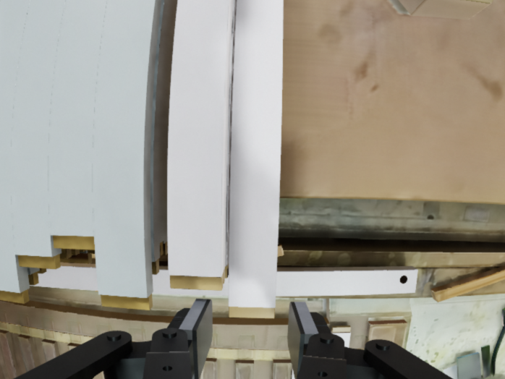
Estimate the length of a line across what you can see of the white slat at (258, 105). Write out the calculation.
True size ≈ 2.2 cm
Endpoints: (232, 105), (282, 106)
Size in pixels = sqrt((282 - 232)^2 + (106 - 105)^2) = 50 px
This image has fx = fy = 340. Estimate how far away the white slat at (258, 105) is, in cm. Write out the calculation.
Distance = focal length * true size / size in pixels = 340 * 2.2 / 50 = 15.0 cm
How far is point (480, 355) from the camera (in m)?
0.429
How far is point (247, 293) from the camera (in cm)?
16.0
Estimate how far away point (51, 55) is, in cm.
12.4
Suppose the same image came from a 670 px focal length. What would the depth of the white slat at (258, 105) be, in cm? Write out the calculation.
Distance = focal length * true size / size in pixels = 670 * 2.2 / 50 = 29.5 cm
